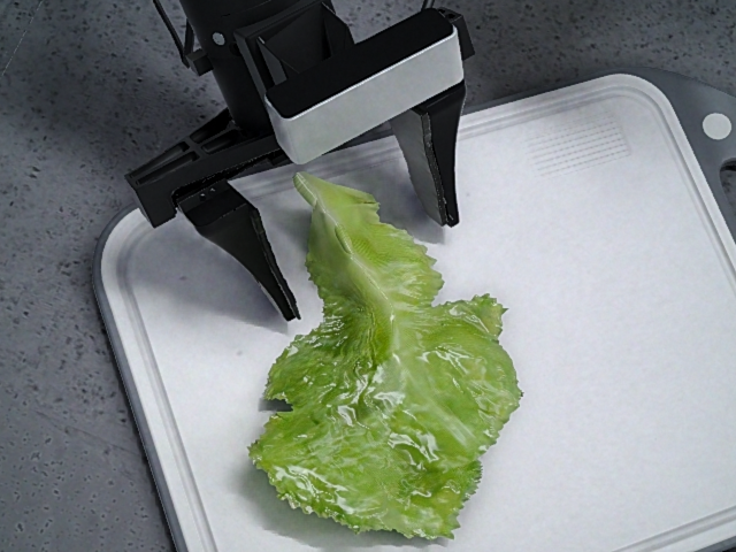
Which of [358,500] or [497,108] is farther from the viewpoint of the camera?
[497,108]

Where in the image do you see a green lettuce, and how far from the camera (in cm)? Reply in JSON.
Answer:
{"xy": [442, 385], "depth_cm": 59.5}

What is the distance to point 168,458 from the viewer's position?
57.7cm

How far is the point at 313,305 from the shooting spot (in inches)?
23.99

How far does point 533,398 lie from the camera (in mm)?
610

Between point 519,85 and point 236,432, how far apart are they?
0.751 ft

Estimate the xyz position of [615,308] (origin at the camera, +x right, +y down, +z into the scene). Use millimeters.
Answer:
(117, 15, 630)

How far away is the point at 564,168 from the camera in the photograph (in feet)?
2.134

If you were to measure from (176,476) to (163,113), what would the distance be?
6.96 inches

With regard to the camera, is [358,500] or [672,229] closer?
[358,500]

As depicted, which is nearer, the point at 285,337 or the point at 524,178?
the point at 285,337

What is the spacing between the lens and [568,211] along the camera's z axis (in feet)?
2.111

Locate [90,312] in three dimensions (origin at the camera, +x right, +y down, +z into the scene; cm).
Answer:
(-12.5, 1.6, 60.2)

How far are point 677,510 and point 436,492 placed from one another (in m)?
0.114

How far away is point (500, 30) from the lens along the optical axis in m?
0.680

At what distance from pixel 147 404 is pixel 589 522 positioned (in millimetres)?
202

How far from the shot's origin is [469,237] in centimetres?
63.1

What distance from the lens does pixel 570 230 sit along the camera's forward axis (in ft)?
2.100
